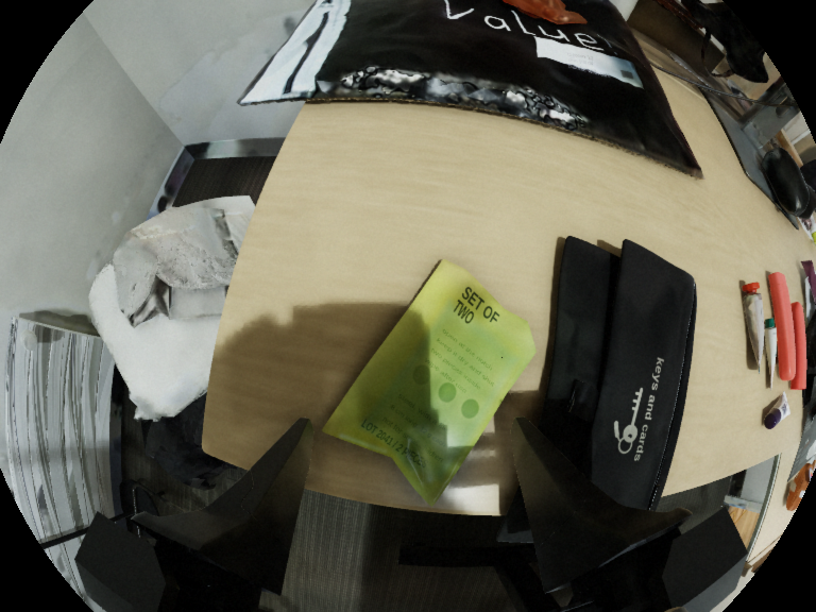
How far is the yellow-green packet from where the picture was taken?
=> Around 0.130 m.
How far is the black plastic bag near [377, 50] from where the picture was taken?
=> Around 0.163 m.
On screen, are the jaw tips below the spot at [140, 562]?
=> No.
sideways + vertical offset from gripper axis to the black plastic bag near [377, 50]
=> Left by 0.024 m and up by 0.186 m.
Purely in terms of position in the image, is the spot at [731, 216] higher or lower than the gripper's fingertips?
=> Higher.
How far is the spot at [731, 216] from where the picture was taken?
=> Around 0.170 m.
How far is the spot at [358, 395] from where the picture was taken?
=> Around 0.126 m.
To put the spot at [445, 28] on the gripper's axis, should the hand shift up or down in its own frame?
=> Up.
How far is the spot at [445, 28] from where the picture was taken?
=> Around 0.172 m.
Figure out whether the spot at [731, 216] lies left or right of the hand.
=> Right.
